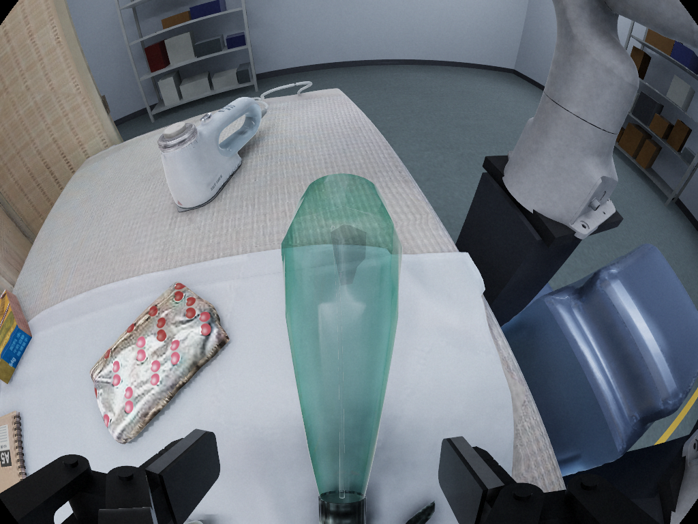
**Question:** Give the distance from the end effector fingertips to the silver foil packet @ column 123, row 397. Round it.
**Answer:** about 21 centimetres

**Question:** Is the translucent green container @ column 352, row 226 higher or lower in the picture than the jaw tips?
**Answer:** higher

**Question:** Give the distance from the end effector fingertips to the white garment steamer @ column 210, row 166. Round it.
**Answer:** about 36 centimetres

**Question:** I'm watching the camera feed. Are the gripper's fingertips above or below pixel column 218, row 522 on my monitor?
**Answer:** above

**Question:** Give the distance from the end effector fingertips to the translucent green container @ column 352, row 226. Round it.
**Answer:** about 14 centimetres

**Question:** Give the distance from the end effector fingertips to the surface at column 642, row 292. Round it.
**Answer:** about 39 centimetres

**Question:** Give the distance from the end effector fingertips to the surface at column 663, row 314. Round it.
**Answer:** about 41 centimetres

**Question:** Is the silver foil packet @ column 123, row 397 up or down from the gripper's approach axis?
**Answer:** down

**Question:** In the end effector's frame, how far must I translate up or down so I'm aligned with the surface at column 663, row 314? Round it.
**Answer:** up by 2 centimetres

